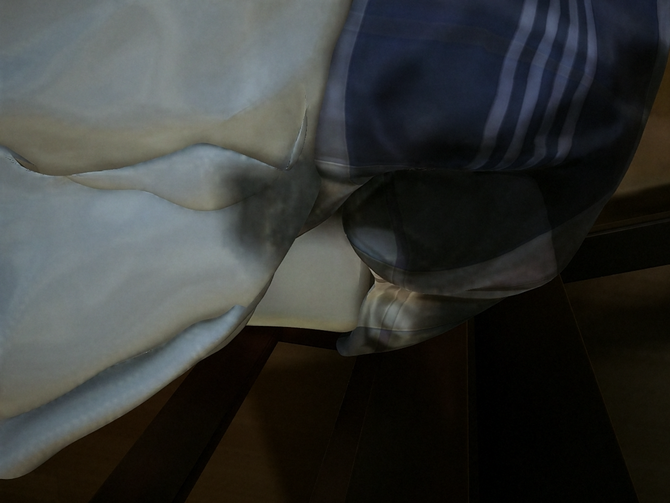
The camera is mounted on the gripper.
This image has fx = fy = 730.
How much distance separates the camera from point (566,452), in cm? ~49.1 centimeters
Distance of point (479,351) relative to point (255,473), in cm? ~70.3 centimeters
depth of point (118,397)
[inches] ~12.6 inches
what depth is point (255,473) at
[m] ~1.250 meters
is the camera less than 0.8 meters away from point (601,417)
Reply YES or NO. YES
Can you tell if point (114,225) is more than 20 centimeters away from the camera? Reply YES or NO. YES
